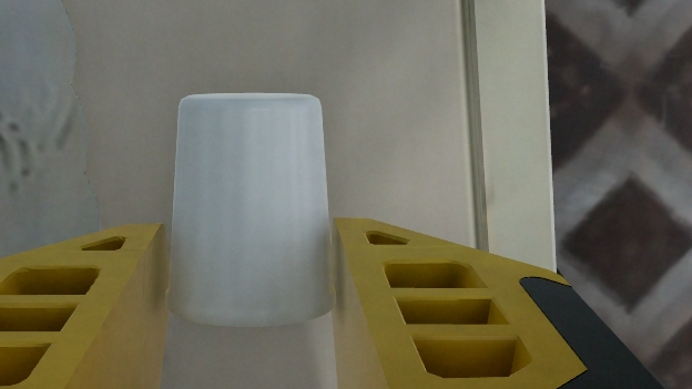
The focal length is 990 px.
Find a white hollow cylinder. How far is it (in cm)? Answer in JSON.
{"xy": [262, 147], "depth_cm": 13.1}
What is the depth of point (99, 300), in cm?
11.2
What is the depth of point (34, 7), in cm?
19.6
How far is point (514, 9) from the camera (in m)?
0.195
